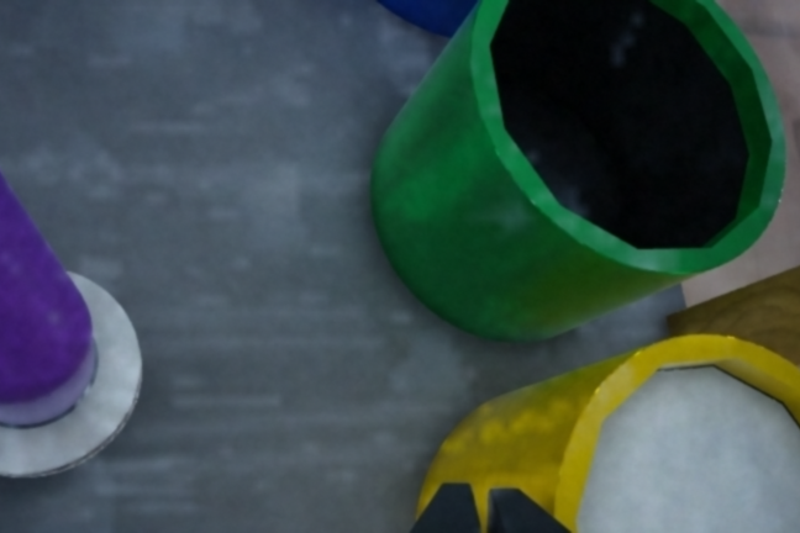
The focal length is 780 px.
Question: what sideways move puts the gripper in line with the point at (124, 198), in inches?
Answer: left by 3.4

Question: Give me the side offset to the point at (320, 230), measured from the fingertips. Answer in inches.
Answer: left by 1.4

Question: Looking at the image, how far left or right of the fingertips is the point at (703, 307), in inches?
Answer: right by 3.4

Question: How much up or down, in tool terms, separates the jaws' aim from the point at (320, 230), in inches?
Answer: up by 0.6

